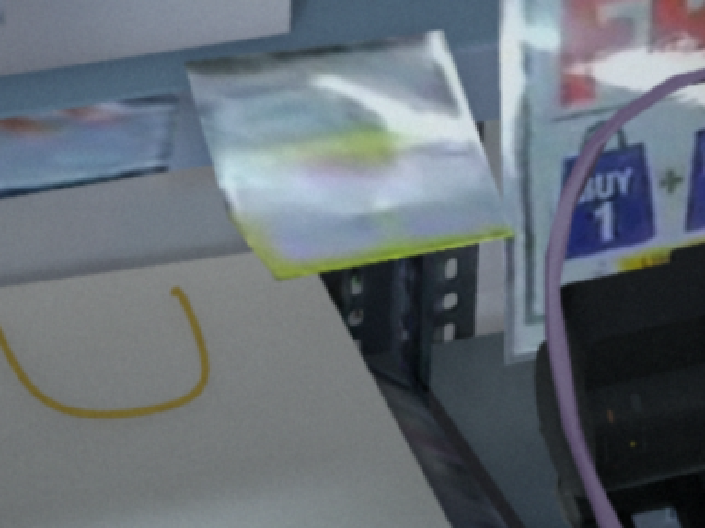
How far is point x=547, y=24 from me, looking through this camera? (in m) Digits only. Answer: 1.63
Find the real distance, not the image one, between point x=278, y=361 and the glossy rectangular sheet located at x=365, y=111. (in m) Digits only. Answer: 0.45
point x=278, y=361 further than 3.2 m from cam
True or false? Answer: False
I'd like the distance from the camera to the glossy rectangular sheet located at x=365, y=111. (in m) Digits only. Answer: 1.63
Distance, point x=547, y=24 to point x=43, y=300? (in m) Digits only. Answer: 0.53
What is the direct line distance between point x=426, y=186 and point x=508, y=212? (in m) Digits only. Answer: 0.04
